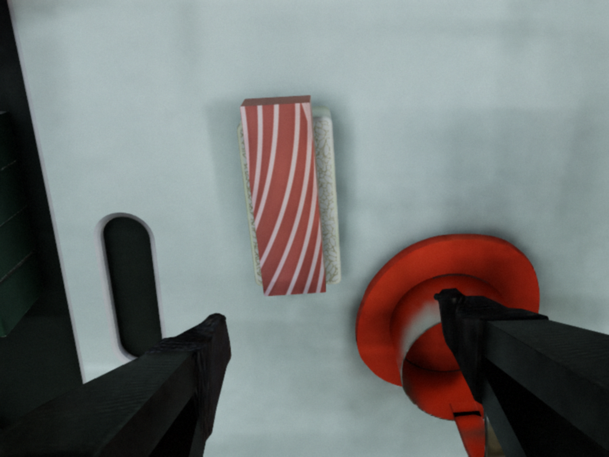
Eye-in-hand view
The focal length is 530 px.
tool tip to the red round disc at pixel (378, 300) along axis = 3.1 in
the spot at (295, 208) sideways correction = 0.4 in left
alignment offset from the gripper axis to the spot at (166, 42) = 2.3 in left / 2.3 in up
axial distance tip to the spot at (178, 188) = 3.7 in
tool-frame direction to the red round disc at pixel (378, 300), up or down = down
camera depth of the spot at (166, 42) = 8.1 in
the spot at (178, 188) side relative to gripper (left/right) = left
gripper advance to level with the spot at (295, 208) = 2.3 in
